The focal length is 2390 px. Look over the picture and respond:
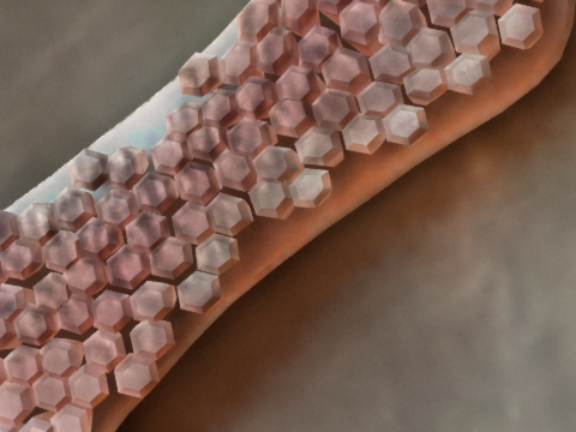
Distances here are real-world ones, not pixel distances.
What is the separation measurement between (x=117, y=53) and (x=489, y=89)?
0.262ft

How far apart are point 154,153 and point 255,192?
21 millimetres

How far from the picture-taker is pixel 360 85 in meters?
0.461

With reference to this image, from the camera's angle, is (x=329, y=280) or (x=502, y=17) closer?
(x=502, y=17)

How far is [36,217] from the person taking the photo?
1.509 feet

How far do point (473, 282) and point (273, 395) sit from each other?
0.154 feet

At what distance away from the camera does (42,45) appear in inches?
19.78

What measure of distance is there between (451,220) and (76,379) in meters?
0.086

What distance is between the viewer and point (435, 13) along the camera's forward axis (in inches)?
18.00

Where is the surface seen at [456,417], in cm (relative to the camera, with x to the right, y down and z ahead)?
(3.4, 4.1, 48.2)

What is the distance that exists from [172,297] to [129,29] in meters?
0.069

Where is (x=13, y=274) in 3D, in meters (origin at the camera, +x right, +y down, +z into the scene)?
(-0.053, 0.011, 0.460)

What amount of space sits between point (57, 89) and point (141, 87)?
0.058 feet

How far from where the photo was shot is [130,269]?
1.500ft

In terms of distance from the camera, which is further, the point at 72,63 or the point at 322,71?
the point at 72,63

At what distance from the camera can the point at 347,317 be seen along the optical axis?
0.487 m

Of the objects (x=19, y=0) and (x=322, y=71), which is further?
(x=19, y=0)

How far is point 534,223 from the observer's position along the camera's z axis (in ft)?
1.594

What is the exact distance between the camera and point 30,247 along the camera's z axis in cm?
46.0

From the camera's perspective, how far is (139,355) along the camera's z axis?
1.504 ft

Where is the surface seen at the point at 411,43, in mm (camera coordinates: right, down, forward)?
(24, -33, 458)
